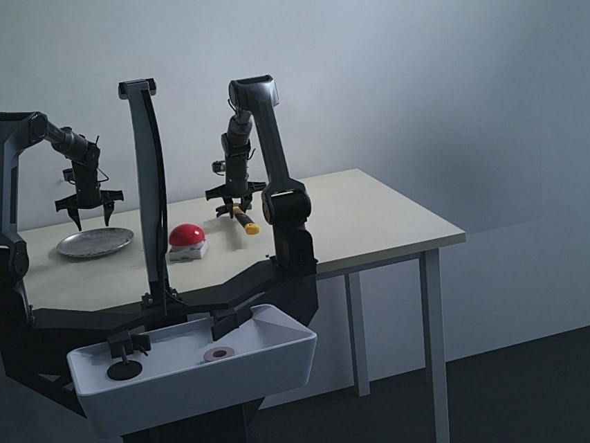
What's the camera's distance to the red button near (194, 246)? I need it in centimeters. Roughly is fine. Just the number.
212

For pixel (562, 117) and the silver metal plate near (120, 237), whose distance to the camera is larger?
pixel (562, 117)

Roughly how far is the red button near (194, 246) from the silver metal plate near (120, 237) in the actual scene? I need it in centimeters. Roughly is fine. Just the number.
31

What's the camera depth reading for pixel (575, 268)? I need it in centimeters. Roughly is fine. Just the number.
313

